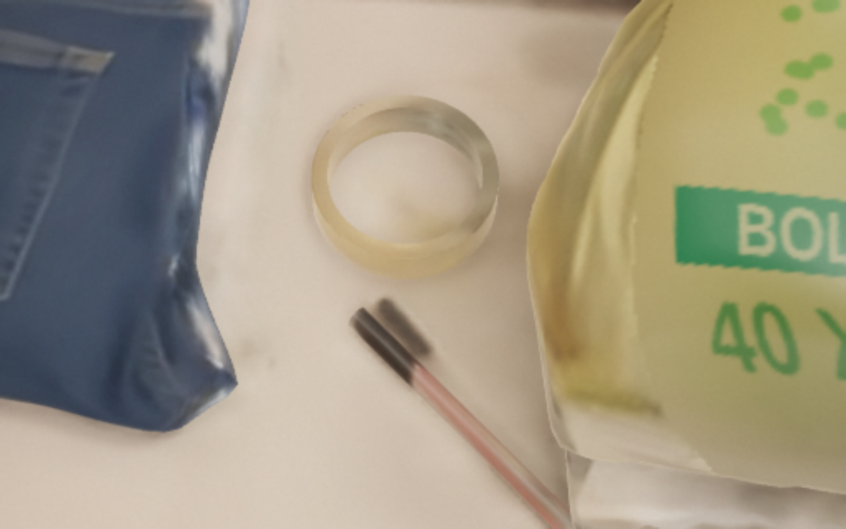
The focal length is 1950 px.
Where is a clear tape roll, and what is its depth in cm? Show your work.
Pixel: (344, 131)
Edge pixels: (312, 186), (498, 186)
Size in the image = 498 − 312 = 186 px
Physical size ≈ 9.1 cm
Depth = focal length × physical size ÷ size in the image = 1950 × 9.1 ÷ 186 = 95.4 cm
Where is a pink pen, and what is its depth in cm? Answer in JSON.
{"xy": [407, 367], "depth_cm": 92.4}
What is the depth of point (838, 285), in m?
0.771
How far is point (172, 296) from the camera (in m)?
0.909
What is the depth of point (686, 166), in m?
0.793
